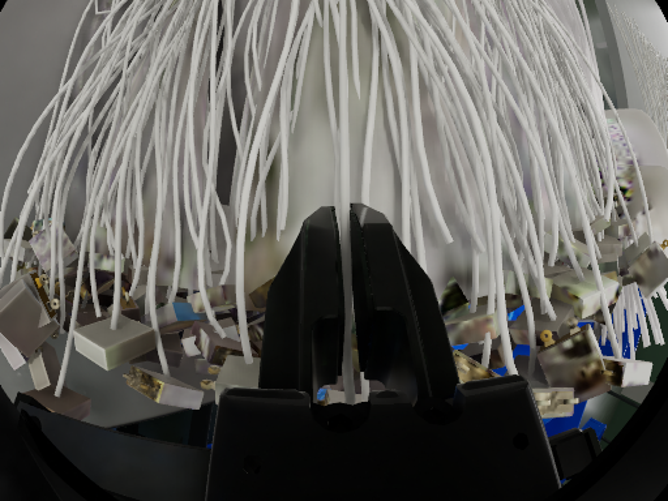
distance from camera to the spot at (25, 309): 101 millimeters
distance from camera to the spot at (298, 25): 176 millimeters
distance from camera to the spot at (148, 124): 196 millimeters
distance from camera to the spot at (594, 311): 114 millimeters
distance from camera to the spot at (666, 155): 189 millimeters
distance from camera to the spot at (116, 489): 27 millimeters
